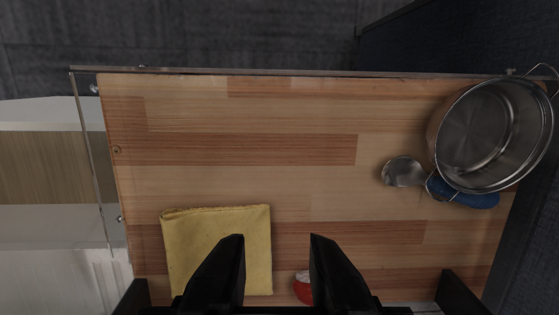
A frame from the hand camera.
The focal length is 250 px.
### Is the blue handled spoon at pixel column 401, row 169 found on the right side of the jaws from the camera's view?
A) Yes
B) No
A

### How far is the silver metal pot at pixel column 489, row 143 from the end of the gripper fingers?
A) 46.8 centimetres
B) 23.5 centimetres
B

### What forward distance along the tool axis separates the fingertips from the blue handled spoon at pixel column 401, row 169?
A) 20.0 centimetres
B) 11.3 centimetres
B

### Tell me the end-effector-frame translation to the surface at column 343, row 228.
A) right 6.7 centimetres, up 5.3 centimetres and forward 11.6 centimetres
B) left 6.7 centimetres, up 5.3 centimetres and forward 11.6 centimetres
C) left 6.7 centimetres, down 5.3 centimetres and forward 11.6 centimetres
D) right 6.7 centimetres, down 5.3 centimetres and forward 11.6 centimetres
D

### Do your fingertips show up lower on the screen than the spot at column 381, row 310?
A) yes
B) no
B

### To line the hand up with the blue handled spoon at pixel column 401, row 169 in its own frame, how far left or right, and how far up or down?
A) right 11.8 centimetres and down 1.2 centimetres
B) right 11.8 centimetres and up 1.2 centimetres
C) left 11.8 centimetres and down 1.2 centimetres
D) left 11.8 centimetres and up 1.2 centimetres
B

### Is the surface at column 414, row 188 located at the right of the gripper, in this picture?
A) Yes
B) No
A

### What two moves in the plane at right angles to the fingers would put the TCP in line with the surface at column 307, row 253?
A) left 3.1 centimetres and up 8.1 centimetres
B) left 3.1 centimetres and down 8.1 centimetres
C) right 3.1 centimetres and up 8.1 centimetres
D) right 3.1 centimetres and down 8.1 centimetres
D

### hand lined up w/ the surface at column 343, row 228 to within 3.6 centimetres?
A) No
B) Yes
A

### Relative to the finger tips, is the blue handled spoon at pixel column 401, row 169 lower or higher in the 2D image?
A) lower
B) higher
B

